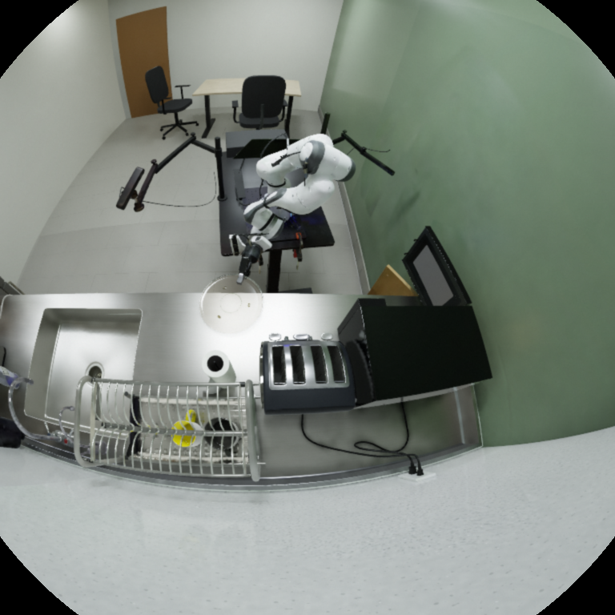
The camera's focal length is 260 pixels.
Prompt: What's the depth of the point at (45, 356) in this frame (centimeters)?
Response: 83.8 cm

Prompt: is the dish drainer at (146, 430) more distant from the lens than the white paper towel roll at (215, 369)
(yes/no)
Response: no

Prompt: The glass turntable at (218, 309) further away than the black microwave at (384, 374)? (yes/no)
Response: yes

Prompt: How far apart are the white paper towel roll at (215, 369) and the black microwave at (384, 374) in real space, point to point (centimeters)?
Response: 54.4 cm

